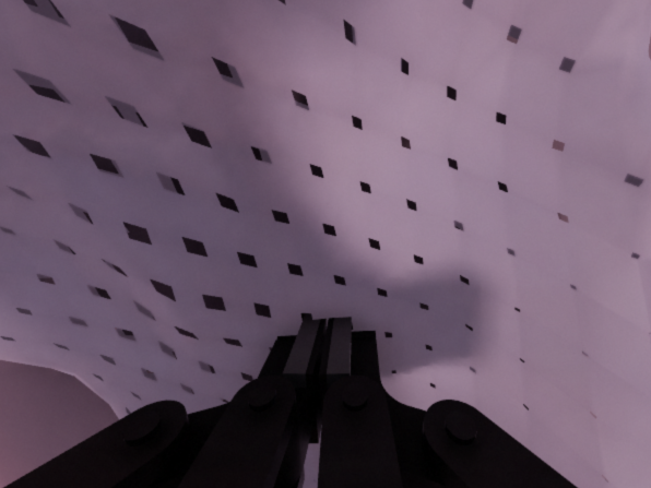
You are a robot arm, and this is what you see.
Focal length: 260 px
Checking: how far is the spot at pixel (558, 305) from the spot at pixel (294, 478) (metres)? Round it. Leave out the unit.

0.07

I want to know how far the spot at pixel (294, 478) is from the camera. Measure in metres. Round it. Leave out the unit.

0.05

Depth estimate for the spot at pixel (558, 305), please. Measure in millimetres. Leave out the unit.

57

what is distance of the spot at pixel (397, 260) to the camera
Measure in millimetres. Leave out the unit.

71

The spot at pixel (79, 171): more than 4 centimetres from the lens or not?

yes

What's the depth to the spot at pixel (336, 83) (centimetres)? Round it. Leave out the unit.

6

